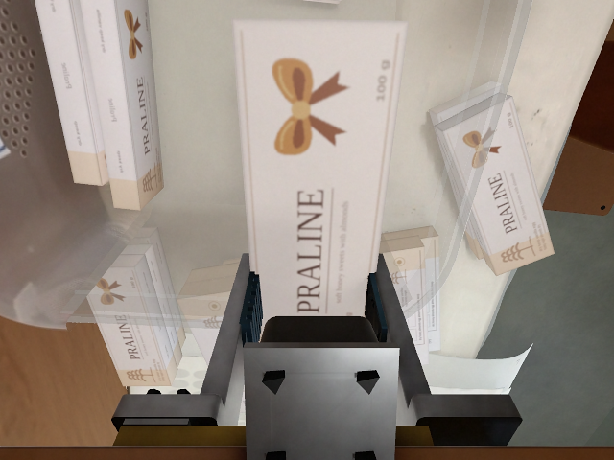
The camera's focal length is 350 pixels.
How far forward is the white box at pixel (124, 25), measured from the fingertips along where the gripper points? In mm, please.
about 145 millimetres
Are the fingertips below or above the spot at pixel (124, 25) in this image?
below
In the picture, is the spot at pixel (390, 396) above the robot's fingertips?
no
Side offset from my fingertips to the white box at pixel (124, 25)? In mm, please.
left: 124 millimetres
